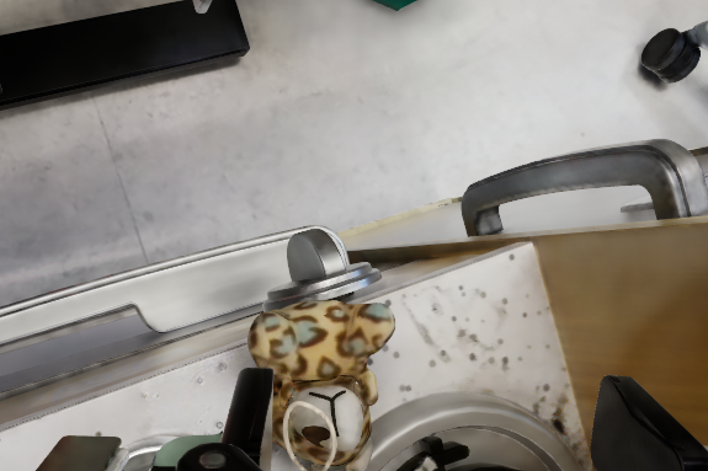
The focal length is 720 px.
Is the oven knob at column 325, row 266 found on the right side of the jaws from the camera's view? No
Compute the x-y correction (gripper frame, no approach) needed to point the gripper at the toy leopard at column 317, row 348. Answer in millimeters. Move 27 millimeters to the left and 17 millimeters down.
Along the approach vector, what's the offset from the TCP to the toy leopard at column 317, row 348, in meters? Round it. 0.07 meters or so.
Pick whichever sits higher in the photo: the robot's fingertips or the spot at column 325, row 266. The spot at column 325, row 266 is higher in the photo.
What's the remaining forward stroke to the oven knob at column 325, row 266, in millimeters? Approximately 141 millimeters.
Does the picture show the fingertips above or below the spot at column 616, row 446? In the picture, the fingertips are above the spot at column 616, row 446.
